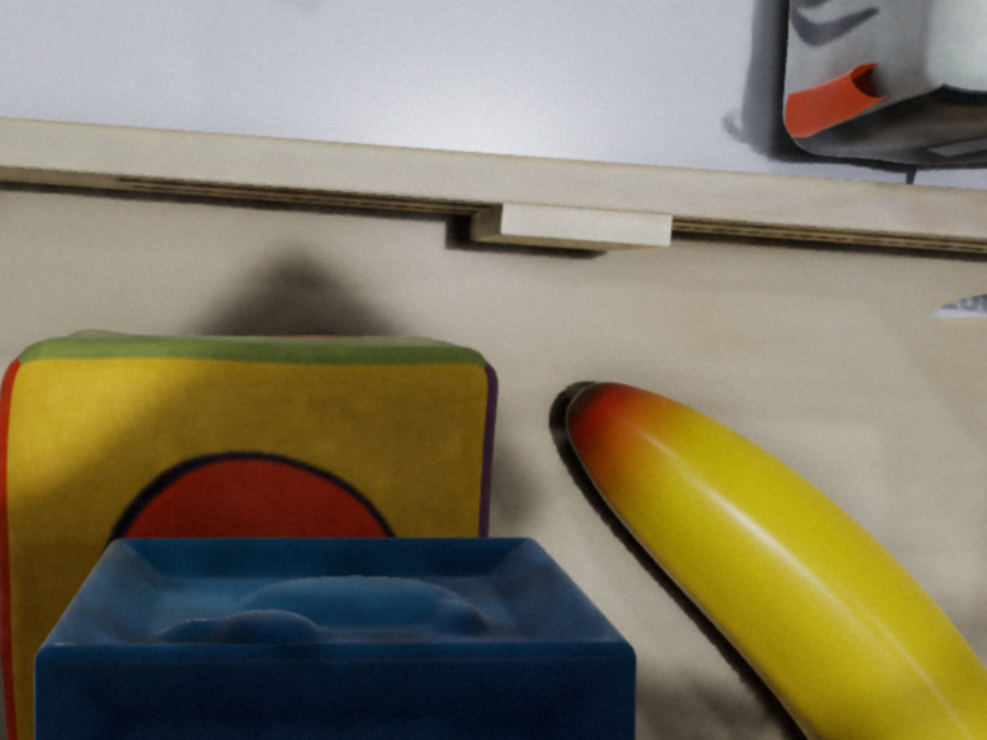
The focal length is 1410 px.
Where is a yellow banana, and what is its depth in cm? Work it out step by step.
Position in the image: (957, 739)
Edges: (770, 687), (919, 585)
Span in the image = sqrt((919 - 770)**2 + (687 - 585)**2) = 181 px
Actual span ~ 3.5 cm
Distance from the camera = focal length * actual span / span in the image = 1410 * 3.5 / 181 = 27.3 cm
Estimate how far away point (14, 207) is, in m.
0.293
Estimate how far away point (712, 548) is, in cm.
26.8
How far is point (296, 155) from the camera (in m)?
0.244
